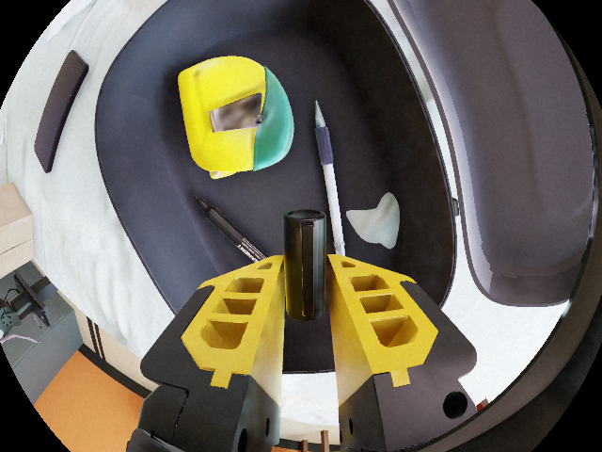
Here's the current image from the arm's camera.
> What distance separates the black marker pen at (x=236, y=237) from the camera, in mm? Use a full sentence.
The depth of the black marker pen at (x=236, y=237) is 177 millimeters.
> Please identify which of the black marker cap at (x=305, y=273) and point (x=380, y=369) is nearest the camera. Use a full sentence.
Between the black marker cap at (x=305, y=273) and point (x=380, y=369), the one that comes first in depth is point (x=380, y=369).
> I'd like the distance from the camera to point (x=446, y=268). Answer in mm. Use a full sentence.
From the viewpoint of this photo, point (x=446, y=268) is 133 millimeters away.
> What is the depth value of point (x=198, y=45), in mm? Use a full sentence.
From the look of it, point (x=198, y=45) is 128 millimeters from the camera.
